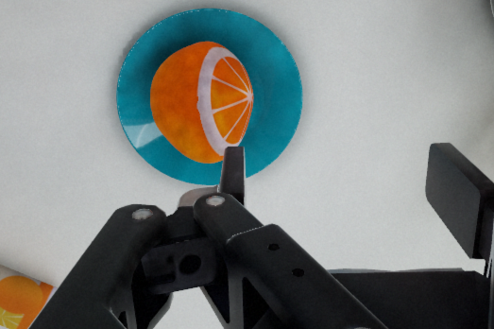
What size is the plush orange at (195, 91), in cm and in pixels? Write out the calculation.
True size ≈ 5.2 cm
Opposite edges: (164, 61), (242, 138)
Apparent size = sqrt((242 - 164)^2 + (138 - 61)^2) = 110 px
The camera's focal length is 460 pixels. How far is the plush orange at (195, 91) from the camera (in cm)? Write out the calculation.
Distance from the camera = focal length * true size / apparent size = 460 * 5.2 / 110 = 21.7 cm
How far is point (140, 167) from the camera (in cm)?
26.9
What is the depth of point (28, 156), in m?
0.265
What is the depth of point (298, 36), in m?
0.246
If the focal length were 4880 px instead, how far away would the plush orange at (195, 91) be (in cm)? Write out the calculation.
Distance from the camera = focal length * true size / apparent size = 4880 * 5.2 / 110 = 230.7 cm
